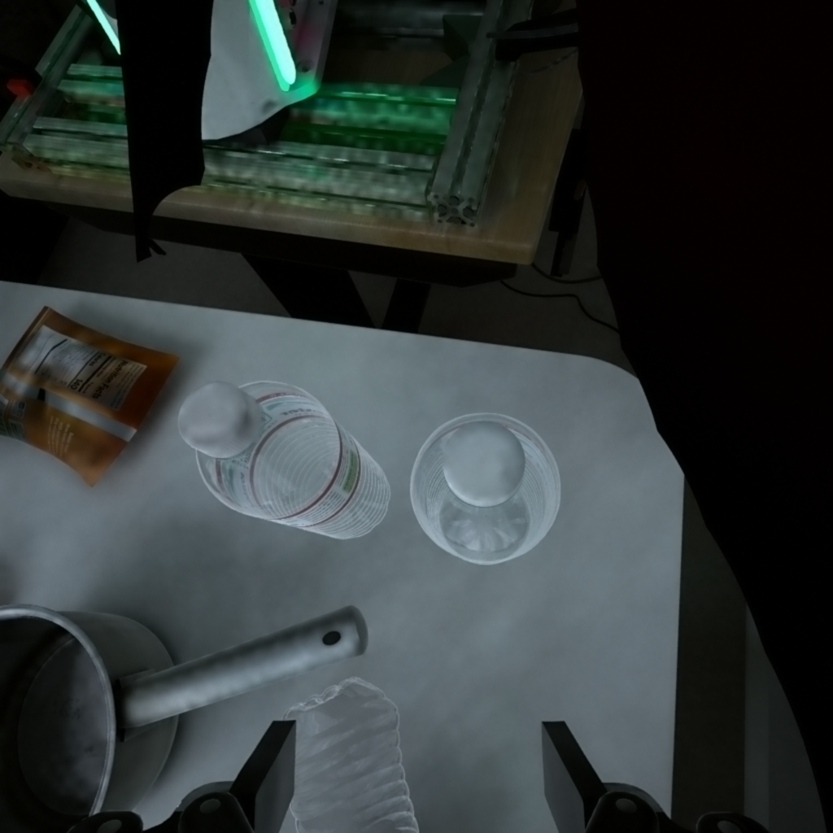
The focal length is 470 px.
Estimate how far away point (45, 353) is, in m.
0.388
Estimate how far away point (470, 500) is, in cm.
15.2
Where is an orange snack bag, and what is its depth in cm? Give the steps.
Location: (85, 425)
Edge pixels: (40, 449), (106, 334)
Size in the image = sqrt((106 - 40)^2 + (449 - 334)^2) = 133 px
Actual size ≈ 10.5 cm
Distance from the camera = focal length * actual size / size in the image = 470 * 10.5 / 133 = 37.1 cm
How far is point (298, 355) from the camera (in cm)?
39.9
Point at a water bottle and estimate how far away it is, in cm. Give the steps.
Location: (301, 447)
Edge pixels: (265, 519), (334, 418)
Size in the image = sqrt((334 - 265)^2 + (519 - 418)^2) = 122 px
Actual size ≈ 5.5 cm
Distance from the camera = focal length * actual size / size in the image = 470 * 5.5 / 122 = 21.2 cm
